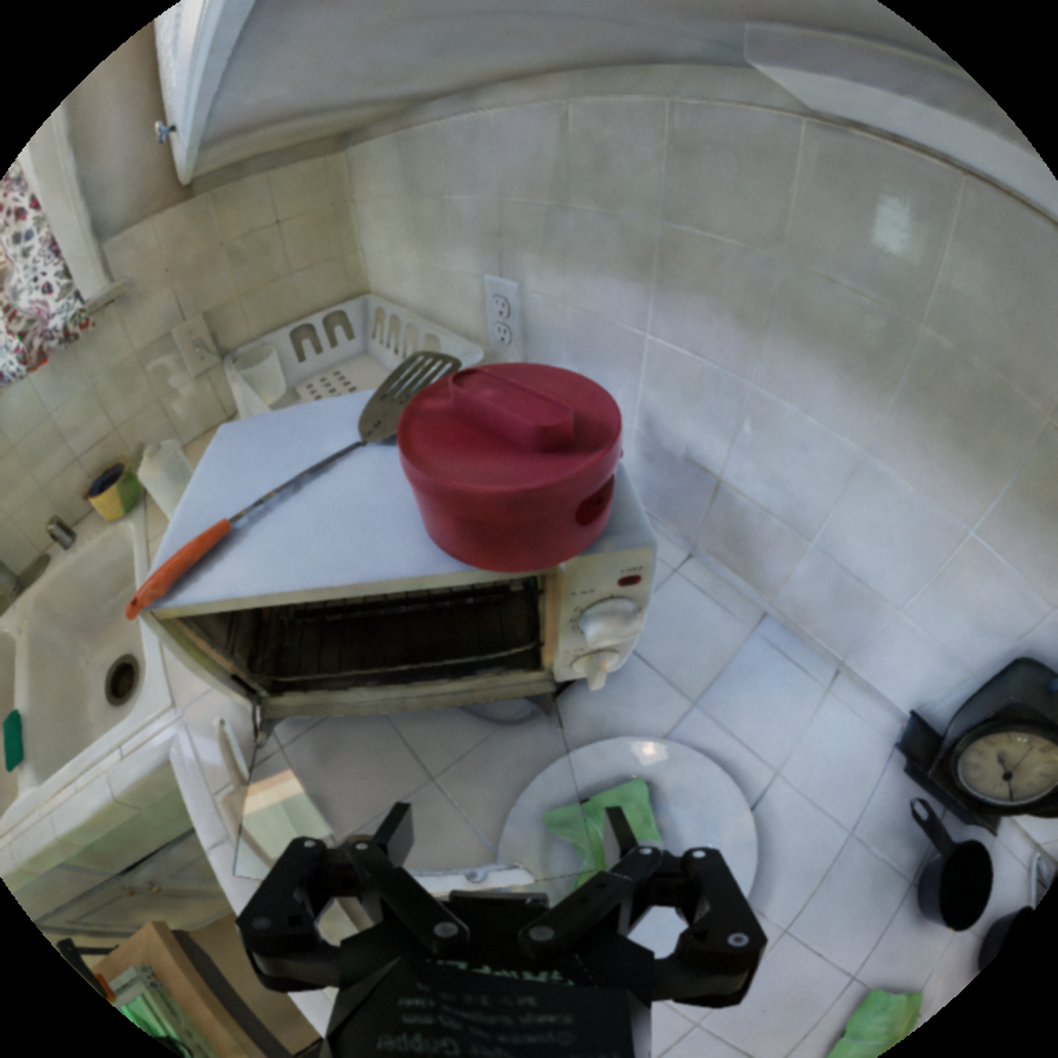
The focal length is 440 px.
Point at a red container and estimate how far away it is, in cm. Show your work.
Position in the image: (546, 437)
Opposite edges: (402, 467), (616, 467)
Apparent span = 616 − 402 = 214 px
Real span ≈ 10.4 cm
Depth = focal length × real span ÷ apparent span = 440 × 10.4 ÷ 214 = 21.4 cm
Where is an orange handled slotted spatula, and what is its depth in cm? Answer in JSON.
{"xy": [376, 411], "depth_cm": 31.9}
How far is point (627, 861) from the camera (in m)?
0.114
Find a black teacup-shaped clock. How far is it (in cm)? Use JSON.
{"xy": [959, 752], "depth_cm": 22.3}
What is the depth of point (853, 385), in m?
0.246
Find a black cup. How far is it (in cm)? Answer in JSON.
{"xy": [930, 813], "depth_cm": 22.0}
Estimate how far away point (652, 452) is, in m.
0.460
